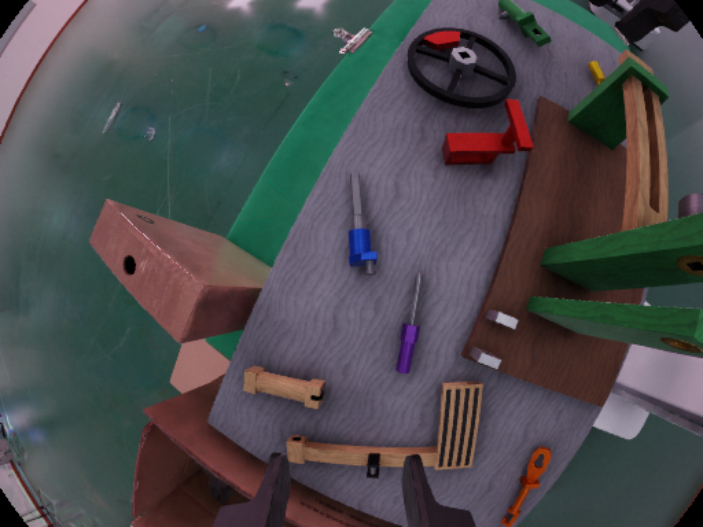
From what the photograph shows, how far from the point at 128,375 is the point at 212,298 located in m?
1.704

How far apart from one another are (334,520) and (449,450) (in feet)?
0.481

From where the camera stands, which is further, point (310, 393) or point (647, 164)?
point (310, 393)

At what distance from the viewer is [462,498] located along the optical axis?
0.673 ft

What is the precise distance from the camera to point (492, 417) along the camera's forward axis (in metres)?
0.212

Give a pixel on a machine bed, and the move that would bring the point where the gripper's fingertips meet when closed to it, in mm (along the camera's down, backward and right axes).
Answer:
[643,157], offset (-148, -17, 195)

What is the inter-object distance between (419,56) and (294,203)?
28.1 centimetres

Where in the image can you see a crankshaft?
[359,240]

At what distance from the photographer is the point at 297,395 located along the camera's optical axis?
8.69 inches

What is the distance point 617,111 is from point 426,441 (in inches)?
13.88

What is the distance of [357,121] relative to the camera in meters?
0.255

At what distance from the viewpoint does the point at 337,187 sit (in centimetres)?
25.2

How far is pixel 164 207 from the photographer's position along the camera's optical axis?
1274 millimetres

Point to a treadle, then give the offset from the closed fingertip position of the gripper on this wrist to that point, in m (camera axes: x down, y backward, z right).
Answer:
(453,443), offset (0.076, -0.108, 0.089)

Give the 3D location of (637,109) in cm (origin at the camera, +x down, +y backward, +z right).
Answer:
(-11.2, -11.1, 20.8)

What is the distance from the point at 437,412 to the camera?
0.723 ft

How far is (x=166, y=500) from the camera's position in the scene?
0.312 m

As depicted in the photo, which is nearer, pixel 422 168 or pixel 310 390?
pixel 310 390

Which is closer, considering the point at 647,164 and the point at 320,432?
the point at 647,164

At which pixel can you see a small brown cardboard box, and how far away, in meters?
(217, 288), 0.203 meters

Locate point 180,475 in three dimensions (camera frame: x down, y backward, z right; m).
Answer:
(0.383, -0.353, -0.309)

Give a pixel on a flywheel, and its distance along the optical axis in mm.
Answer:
(462,56), 226 mm
